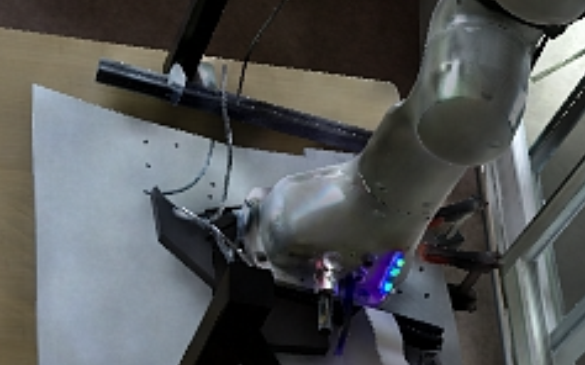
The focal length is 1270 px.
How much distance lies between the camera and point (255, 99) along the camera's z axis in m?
1.741

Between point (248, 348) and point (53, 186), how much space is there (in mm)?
598

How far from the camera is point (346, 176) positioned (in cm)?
151.5

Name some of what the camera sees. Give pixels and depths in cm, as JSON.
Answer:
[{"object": "black clamp", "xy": [460, 260], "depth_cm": 168.1}]

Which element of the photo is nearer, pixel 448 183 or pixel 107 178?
pixel 448 183

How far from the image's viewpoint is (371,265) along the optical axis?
1.511 meters

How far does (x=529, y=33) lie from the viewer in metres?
1.345

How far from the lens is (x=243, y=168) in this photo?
5.495 feet

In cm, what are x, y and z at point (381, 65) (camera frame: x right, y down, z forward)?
(20.6, -27.4, 304.0)

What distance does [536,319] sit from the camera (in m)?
2.558

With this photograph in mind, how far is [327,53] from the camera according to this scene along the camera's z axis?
3.006 m

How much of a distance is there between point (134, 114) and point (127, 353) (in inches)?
14.90

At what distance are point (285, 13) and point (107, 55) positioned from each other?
1.349 m

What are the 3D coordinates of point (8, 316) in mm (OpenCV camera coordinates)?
(-323, 153, 1426)

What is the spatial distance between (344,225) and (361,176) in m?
0.061

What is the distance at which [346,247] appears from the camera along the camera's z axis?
1.506m
